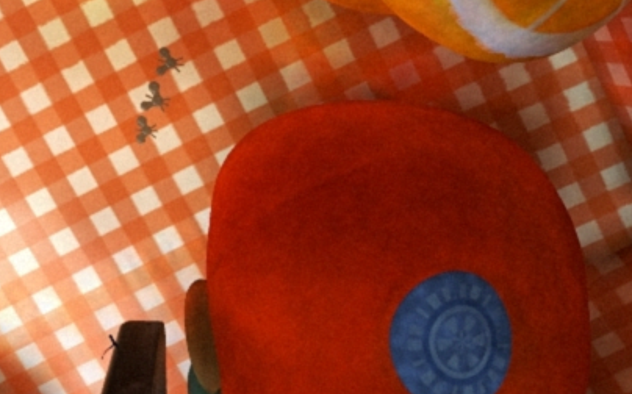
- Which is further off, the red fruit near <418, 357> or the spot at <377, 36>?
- The spot at <377, 36>.
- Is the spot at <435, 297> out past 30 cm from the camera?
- No.
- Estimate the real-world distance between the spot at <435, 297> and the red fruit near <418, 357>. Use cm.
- 0.9 cm.
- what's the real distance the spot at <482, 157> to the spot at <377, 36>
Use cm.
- 5.5 cm.
